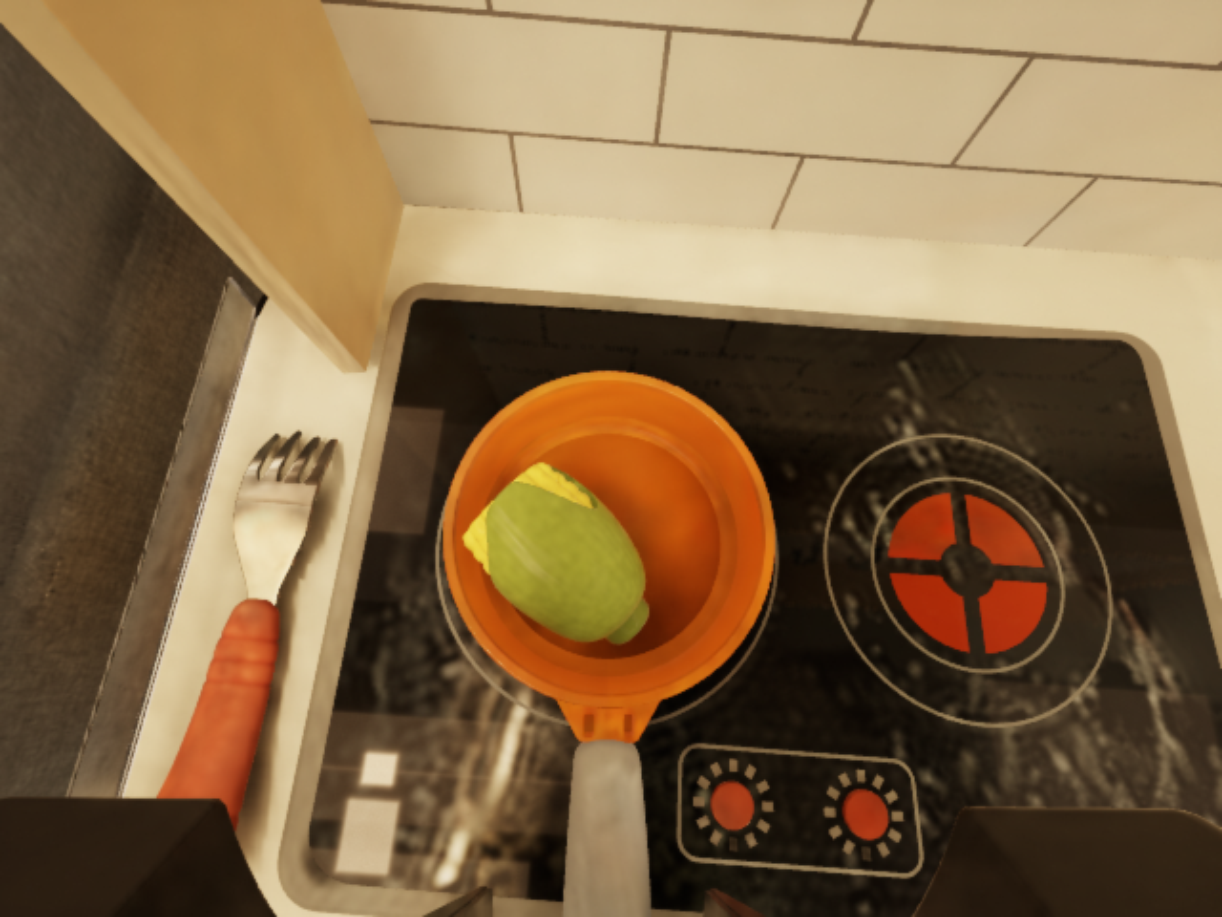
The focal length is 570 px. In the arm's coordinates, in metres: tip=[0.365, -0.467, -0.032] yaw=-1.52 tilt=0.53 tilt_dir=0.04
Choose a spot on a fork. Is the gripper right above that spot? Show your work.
Fork: pixel (209, 738)
Going straight down, the gripper lands at: (598, 870)
Gap right in the image ~ -0.105 m
Gap up in the image ~ 0.031 m
Image right, in the arm's axes = (cos(yaw), sin(yaw)) = (cos(-1.52), sin(-1.52)) = (0.051, -0.999)
Image up, in the arm's axes = (-sin(yaw), cos(yaw)) = (0.999, 0.051)
Move = gap right * image right + gap up * image up = -0.105 * (0.051, -0.999) + 0.031 * (0.999, 0.051) = (0.026, 0.106) m
Target = tip + move = (0.365, -0.467) + (0.026, 0.106) = (0.391, -0.361) m
Distance to move = sqrt(0.026**2 + 0.106**2) = 0.109 m
Lined up (within 0.02 m)? 0.109 >= 0.02, so no
